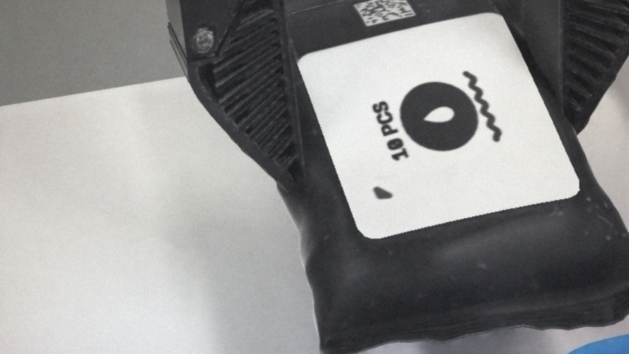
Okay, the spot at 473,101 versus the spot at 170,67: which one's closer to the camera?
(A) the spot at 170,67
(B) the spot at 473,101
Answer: B
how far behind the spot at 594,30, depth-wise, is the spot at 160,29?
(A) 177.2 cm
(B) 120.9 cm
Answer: B
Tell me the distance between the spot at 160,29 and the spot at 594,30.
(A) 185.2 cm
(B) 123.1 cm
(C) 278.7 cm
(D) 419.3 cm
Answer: B
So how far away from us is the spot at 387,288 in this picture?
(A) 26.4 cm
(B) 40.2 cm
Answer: B
